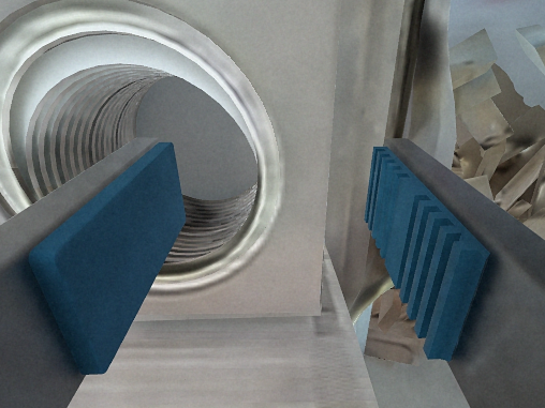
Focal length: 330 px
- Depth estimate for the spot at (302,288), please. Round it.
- About 13 cm.
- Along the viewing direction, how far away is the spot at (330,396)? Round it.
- Somewhere near 12 cm.
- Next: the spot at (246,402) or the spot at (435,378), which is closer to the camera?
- That would be the spot at (246,402).
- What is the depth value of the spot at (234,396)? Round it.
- The camera is 12 cm from the spot at (234,396).
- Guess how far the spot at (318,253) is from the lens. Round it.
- That's 12 cm.
